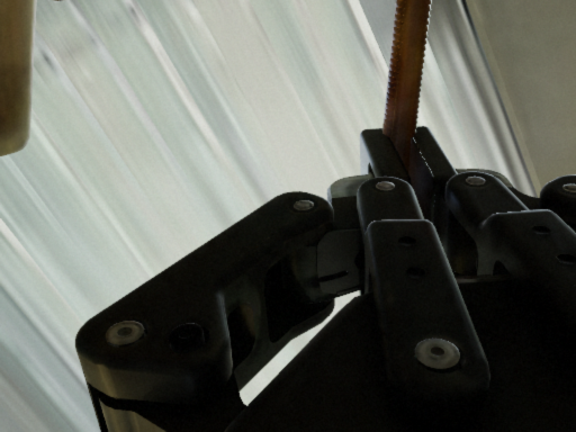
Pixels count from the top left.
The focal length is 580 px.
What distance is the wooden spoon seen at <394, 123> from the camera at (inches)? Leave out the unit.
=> 6.0
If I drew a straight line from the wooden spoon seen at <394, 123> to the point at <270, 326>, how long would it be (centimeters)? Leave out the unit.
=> 6.5
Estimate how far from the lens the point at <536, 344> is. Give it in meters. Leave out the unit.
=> 0.083
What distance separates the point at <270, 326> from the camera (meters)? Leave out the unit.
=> 0.122
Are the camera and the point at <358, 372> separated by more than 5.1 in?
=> nope
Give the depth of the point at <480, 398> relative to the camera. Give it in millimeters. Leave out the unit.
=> 69
